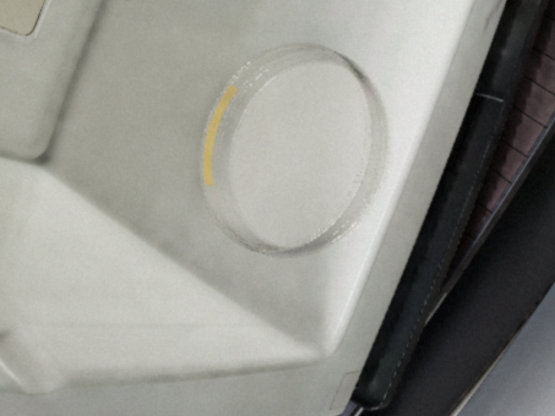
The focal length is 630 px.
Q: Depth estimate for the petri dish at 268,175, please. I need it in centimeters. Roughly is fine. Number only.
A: 27
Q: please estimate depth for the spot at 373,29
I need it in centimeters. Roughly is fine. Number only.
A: 27
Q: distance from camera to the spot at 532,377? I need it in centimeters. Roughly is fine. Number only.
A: 29
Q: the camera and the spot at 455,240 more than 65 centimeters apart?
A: no
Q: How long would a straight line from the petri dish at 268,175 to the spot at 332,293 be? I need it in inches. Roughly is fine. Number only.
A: 2
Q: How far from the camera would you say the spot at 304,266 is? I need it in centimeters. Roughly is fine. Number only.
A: 27
